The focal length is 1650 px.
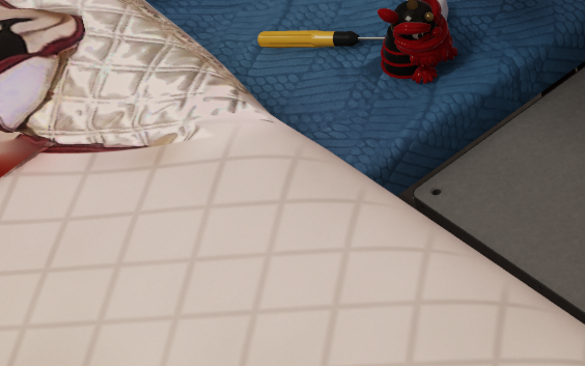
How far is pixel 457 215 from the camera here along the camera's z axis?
159.5 cm

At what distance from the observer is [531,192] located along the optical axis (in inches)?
62.66

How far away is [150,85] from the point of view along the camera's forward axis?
4.999 ft

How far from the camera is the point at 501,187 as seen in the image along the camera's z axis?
160.8 cm

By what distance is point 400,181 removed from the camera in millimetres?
1634

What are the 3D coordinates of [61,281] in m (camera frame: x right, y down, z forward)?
(-0.182, 0.078, 1.318)

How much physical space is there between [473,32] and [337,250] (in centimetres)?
52.1

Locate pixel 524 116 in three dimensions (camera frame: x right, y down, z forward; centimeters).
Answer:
(23.6, -6.8, 167.7)

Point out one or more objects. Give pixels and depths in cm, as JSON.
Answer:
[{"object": "yellow handled screwdriver", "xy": [268, 41], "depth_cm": 177.4}]

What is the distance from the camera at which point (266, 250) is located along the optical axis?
1.29m

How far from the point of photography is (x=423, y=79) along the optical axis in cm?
166.7

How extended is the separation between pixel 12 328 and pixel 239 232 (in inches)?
7.44

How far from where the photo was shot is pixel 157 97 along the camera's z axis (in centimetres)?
150.5
